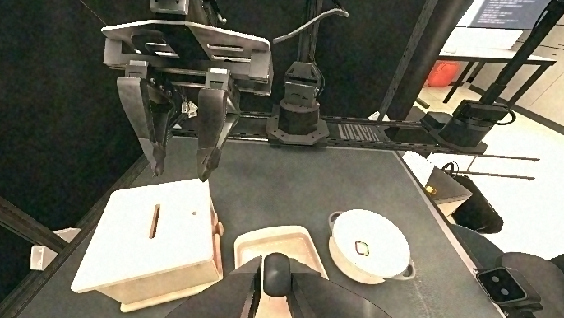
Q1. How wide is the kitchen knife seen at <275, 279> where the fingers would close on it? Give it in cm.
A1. Roughly 1.2 cm

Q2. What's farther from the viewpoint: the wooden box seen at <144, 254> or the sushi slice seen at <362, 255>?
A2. The sushi slice

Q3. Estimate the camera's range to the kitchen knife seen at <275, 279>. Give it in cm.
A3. Roughly 7.9 cm

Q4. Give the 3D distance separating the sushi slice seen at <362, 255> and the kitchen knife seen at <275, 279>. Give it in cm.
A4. Roughly 30.7 cm

